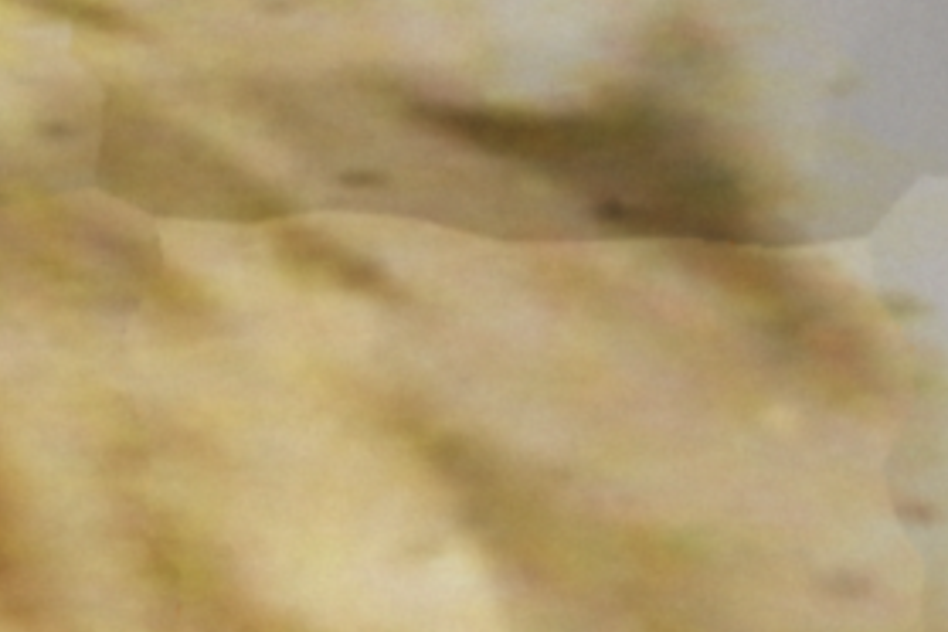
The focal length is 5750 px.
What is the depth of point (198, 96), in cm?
37.7
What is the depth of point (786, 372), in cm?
35.4
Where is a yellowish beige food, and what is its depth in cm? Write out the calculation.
Position in the image: (552, 103)
Opposite edges: (75, 61), (838, 61)
Span in pixels = 838 - 75 = 763 px
Physical span: about 5.1 cm
Distance from the camera = focal length * physical span / span in pixels = 5750 * 5.1 / 763 = 38.4 cm
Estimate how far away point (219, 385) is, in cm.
35.0
